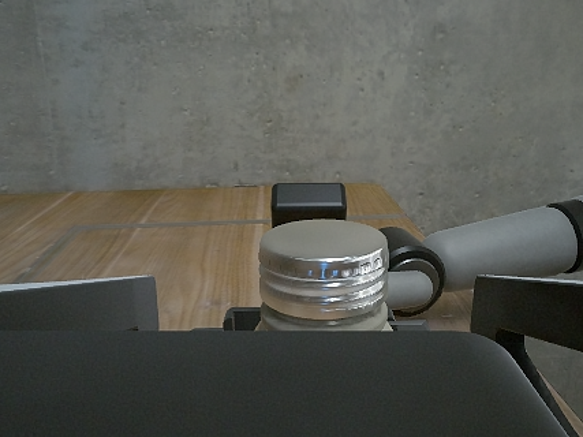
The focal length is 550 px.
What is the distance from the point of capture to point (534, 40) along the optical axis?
0.973m

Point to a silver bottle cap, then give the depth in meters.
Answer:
(335, 268), 0.145 meters

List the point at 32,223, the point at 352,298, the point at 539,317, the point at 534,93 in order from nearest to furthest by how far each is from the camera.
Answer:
1. the point at 539,317
2. the point at 352,298
3. the point at 32,223
4. the point at 534,93

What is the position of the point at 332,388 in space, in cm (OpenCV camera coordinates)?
(0.3, 1.1, 3.7)

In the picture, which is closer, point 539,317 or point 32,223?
point 539,317

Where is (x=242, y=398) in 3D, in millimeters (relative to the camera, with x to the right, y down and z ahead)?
(-3, 12, 37)

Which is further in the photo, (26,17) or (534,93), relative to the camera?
(534,93)

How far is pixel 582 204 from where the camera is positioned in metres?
0.477

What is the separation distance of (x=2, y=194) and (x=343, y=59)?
2.154ft

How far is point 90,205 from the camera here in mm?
912

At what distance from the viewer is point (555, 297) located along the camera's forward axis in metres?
0.086

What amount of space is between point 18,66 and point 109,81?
0.154 meters

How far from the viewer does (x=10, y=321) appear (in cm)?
6.3

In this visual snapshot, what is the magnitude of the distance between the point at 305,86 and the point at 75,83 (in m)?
0.399

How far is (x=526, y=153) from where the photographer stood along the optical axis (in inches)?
40.46

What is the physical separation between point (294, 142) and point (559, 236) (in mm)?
606

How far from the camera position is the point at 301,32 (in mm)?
952

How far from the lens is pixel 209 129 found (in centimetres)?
99.0
